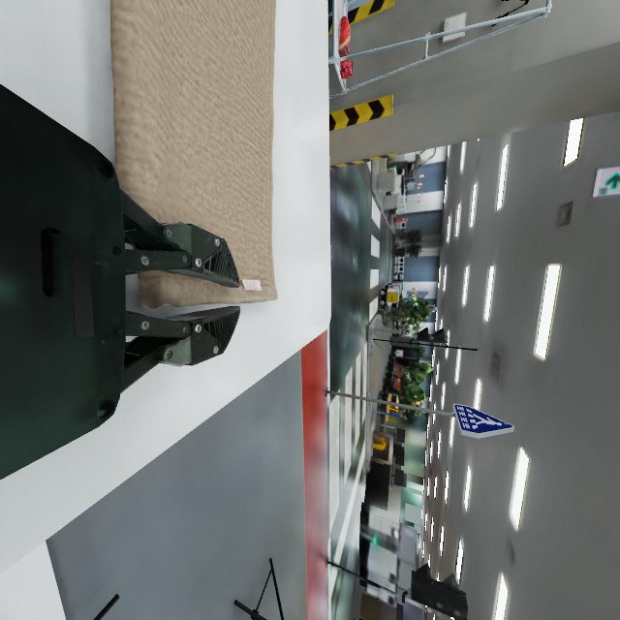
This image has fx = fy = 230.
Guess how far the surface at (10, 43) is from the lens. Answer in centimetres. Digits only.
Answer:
10.2
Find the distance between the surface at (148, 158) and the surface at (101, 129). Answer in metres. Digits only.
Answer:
0.026
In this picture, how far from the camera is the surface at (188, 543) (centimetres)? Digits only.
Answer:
115.5
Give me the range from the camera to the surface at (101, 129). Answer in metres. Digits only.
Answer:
0.133
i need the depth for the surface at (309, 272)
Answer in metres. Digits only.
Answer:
0.415
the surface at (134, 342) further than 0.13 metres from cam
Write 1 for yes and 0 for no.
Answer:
0
